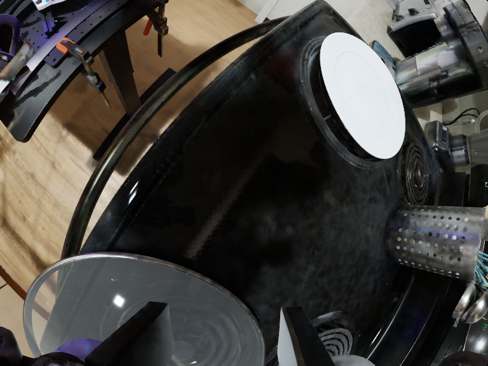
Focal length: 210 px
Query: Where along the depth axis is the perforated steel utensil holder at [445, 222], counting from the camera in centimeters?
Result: 20.9 cm
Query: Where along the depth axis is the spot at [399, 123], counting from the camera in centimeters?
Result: 30.2 cm
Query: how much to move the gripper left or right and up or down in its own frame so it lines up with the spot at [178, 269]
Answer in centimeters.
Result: 5.3 cm to the left, then 1.8 cm down
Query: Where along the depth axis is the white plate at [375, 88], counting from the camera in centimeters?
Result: 29.4 cm
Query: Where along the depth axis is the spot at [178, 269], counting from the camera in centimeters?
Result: 17.3 cm
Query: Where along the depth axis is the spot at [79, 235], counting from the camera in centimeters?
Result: 20.9 cm
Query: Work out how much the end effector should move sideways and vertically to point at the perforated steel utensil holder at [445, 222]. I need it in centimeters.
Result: 31.3 cm to the right, then 0.4 cm up
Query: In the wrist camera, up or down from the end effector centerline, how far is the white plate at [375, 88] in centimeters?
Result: 23.9 cm up
